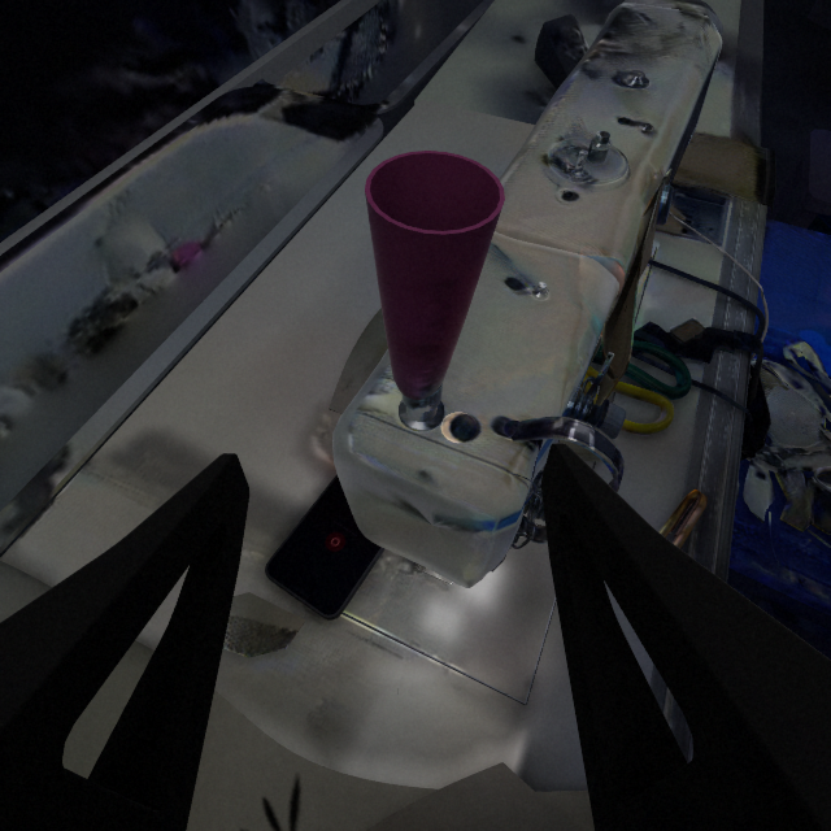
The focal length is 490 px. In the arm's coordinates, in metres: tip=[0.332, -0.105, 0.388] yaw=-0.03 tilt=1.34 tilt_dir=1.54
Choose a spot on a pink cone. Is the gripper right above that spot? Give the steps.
Pink cone: at (425, 300)
Spot straight below the gripper: (407, 654)
Offset right in the picture ~ 0.007 m
Offset up in the picture ~ 0.052 m
Picture right, in the arm's axes = (cos(yaw), sin(yaw)) = (cos(-0.03), sin(-0.03)) = (1.000, -0.030)
Picture up, in the arm's axes = (-sin(yaw), cos(yaw)) = (0.030, 1.000)
Move = offset right * picture right + offset up * picture up = 0.007 * (1.000, -0.030) + 0.052 * (0.030, 1.000) = (0.009, 0.052) m
New position = tip + move = (0.332, -0.105) + (0.009, 0.052) = (0.341, -0.053) m
Length of the move = sqrt(0.009**2 + 0.052**2) = 0.053 m
Lined up (within 0.02 m)? 0.053 >= 0.02, so no
